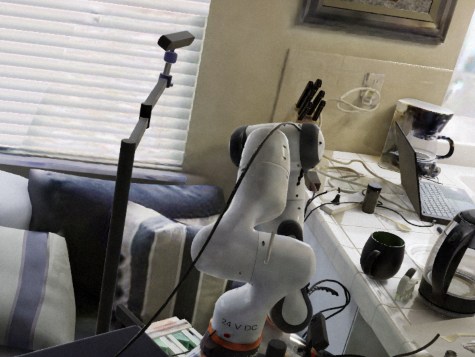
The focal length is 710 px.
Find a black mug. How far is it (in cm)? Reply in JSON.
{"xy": [383, 254], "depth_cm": 177.3}
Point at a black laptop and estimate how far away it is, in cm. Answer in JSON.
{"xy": [438, 197], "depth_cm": 239.4}
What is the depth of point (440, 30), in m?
2.558
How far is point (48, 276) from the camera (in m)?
2.209
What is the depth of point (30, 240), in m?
2.269
